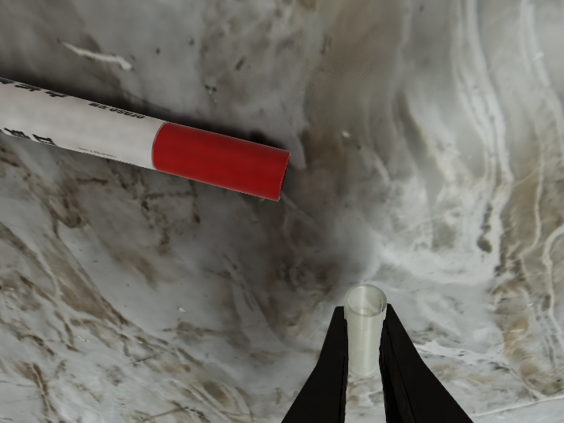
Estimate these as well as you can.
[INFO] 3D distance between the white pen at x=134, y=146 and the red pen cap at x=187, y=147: 1.5 centimetres
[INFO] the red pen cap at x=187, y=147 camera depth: 10.2 centimetres
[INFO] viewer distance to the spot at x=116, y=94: 11.3 centimetres
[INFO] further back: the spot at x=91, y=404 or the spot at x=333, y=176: the spot at x=91, y=404
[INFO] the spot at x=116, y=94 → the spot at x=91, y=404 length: 20.0 centimetres
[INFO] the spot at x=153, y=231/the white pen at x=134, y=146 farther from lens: the spot at x=153, y=231
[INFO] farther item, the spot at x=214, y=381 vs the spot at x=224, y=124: the spot at x=214, y=381
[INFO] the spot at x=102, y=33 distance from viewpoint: 10.4 centimetres
